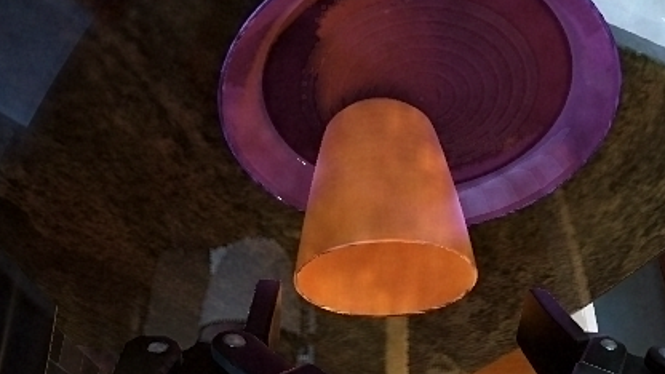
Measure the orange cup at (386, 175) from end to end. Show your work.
True size ≈ 10.5 cm
Endpoints: (386, 97), (386, 316)
Size in the image = 316 − 97 = 219 px
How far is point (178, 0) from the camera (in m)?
0.18
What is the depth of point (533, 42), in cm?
18.3
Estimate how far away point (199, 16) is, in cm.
18.4
